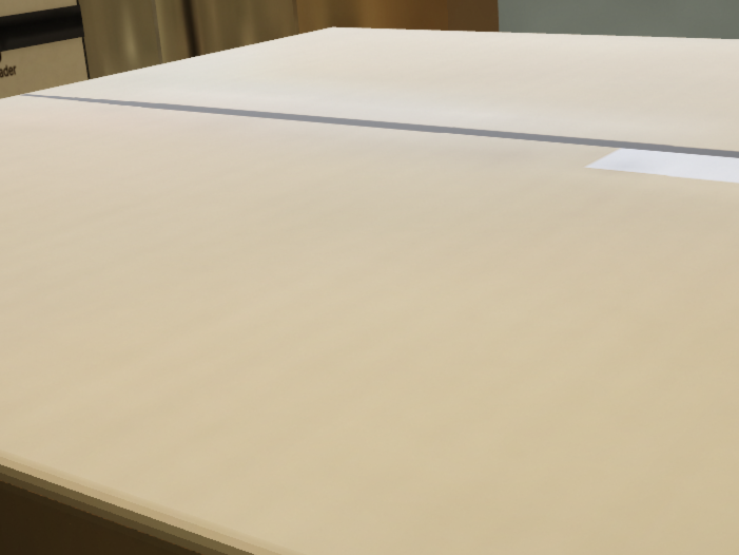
the surface at (470, 442) camera range ... 109 mm
the surface at (251, 417) depth value ... 118 mm
camera depth of the surface at (47, 367) ... 135 mm
the surface at (25, 537) range from camera ... 114 mm
